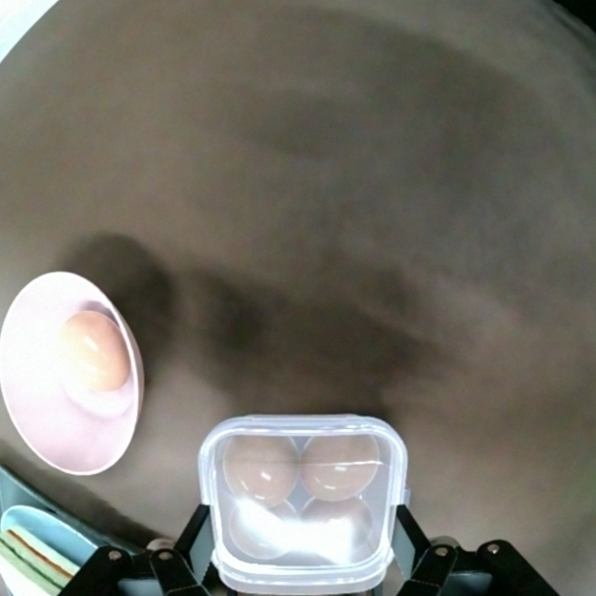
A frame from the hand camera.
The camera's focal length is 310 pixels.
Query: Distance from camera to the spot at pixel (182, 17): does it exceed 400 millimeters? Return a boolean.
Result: false
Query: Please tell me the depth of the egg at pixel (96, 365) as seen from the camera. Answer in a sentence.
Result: Seen from the camera, the egg at pixel (96, 365) lies at a depth of 140 millimeters.
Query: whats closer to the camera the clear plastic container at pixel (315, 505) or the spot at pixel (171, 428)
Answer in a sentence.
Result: Comparing the clear plastic container at pixel (315, 505) with the spot at pixel (171, 428), the nearer to the camera is the clear plastic container at pixel (315, 505).
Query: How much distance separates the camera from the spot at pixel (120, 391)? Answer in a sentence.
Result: The spot at pixel (120, 391) lies at roughly 175 millimeters from the camera.
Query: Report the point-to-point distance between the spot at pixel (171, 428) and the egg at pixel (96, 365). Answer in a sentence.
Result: distance from the spot at pixel (171, 428) to the egg at pixel (96, 365) is roughly 66 millimeters
